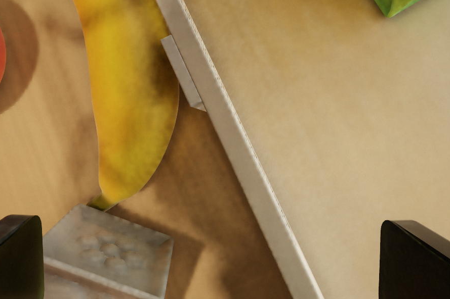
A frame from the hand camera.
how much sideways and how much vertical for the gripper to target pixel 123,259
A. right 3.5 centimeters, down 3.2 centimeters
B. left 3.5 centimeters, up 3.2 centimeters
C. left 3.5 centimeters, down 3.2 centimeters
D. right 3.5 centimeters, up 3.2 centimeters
C
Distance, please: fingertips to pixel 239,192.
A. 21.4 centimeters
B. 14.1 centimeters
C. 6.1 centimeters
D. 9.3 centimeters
D
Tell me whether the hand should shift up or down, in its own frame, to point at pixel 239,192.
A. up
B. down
B
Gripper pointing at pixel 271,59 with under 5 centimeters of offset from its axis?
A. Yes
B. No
B
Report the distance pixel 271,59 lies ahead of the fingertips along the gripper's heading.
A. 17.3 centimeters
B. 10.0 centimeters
B
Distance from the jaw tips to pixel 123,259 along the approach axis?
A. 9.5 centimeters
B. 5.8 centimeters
B
